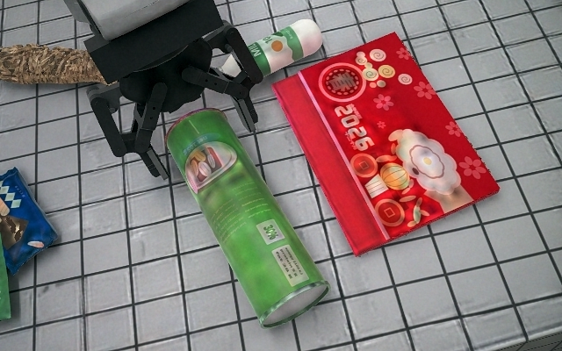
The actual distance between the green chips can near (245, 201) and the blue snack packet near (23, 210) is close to twenty-three centimetres.
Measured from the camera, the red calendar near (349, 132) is fifty-five centimetres away.
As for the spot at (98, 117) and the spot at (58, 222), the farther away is the spot at (58, 222).
